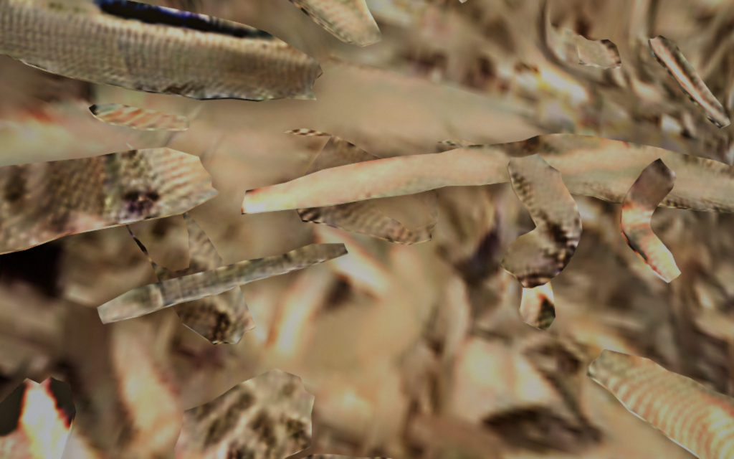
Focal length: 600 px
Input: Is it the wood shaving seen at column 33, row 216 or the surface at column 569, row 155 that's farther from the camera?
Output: surface at column 569, row 155
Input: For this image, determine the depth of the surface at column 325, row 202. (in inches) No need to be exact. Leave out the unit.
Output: 6
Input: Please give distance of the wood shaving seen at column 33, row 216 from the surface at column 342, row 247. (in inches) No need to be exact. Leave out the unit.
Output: 3
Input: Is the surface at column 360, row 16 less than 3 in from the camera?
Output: No
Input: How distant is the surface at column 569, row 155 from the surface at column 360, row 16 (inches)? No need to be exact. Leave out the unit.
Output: 3
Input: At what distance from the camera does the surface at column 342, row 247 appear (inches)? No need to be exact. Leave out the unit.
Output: 6
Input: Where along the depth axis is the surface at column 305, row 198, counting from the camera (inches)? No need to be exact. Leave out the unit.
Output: 6
